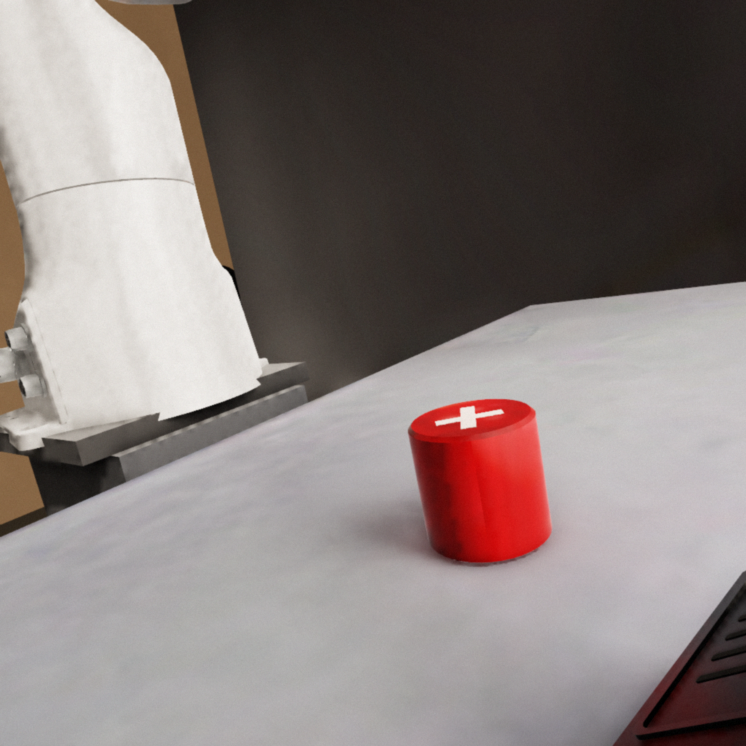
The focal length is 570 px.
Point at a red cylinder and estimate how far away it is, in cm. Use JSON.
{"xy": [498, 463], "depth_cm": 12.4}
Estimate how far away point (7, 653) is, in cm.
13.1
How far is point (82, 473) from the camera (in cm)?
34.3
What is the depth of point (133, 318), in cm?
33.4
